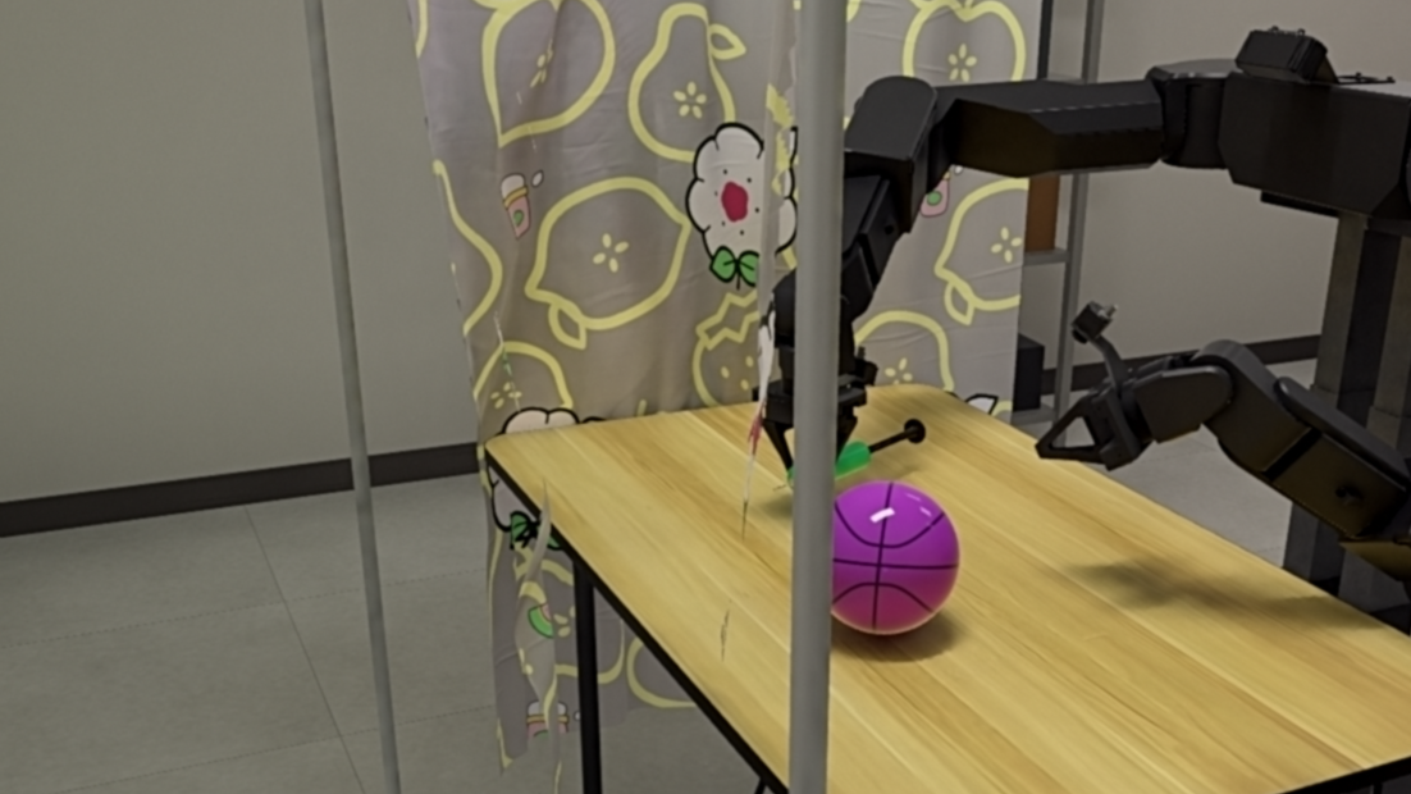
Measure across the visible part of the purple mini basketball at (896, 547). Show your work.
Real span ≈ 12.7 cm
Opposite edges: (894, 632), (898, 483)
Apparent span = √((898 - 894)² + (632 - 483)²) = 149 px
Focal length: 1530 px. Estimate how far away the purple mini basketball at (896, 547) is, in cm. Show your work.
Depth = focal length × real span / apparent span = 1530 × 12.7 / 149 = 130.4 cm
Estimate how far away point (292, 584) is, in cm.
318.9
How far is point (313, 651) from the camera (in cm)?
291.1
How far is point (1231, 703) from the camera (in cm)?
123.4
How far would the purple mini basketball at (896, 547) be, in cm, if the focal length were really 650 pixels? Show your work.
Depth = focal length × real span / apparent span = 650 × 12.7 / 149 = 55.4 cm
